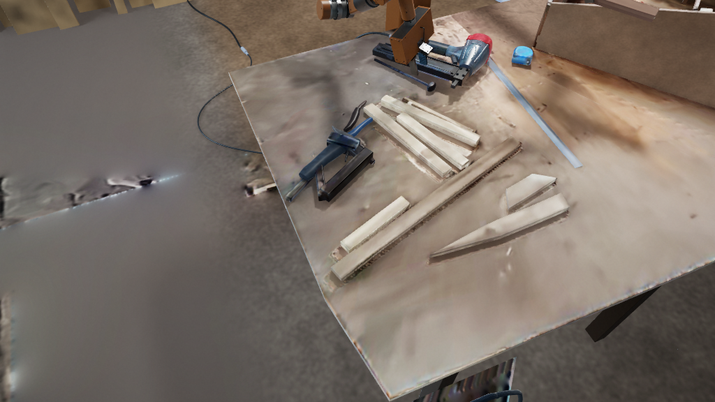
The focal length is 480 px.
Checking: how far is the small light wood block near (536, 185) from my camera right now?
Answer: 1.32 metres
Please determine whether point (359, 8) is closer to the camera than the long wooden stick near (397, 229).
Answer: No
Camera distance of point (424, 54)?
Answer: 1.45 metres
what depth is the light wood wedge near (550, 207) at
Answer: 1.27 metres
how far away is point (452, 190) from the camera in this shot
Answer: 1.31 metres
